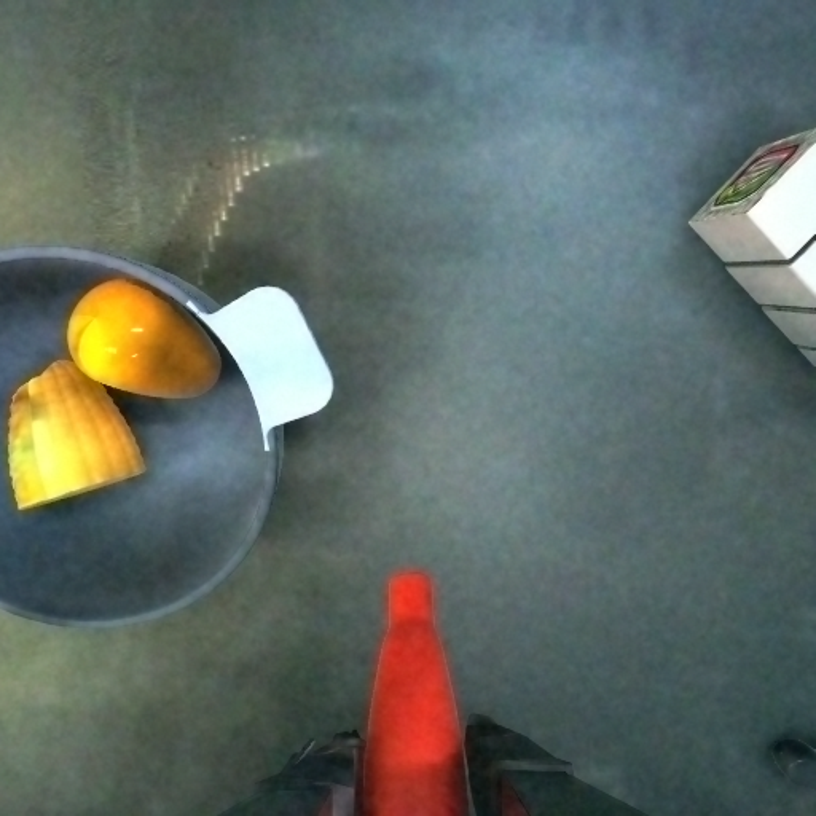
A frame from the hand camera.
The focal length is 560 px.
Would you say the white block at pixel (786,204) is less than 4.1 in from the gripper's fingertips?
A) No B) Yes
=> A
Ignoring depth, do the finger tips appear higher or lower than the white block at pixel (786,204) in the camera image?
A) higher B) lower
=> B
